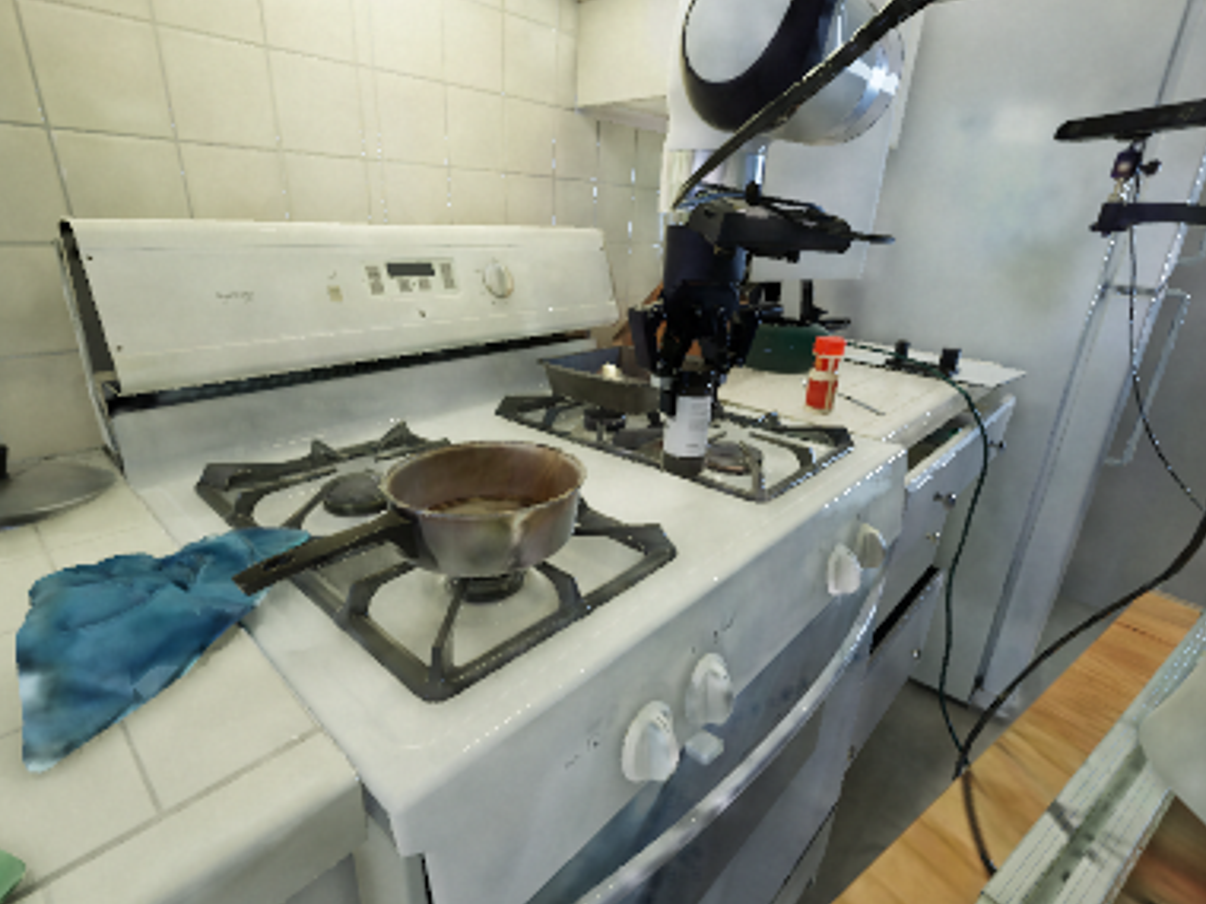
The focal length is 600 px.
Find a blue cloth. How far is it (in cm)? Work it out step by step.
Pixel: (134, 604)
Endpoints: (19, 690), (261, 526)
Apparent span = sqrt((261 - 19)^2 + (690 - 526)^2) = 292 px
Actual span: about 19.1 cm
Distance = focal length * actual span / apparent span = 600 * 19.1 / 292 = 39.2 cm
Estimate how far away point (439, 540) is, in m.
0.431
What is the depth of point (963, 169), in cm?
133.5
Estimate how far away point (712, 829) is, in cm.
60.3
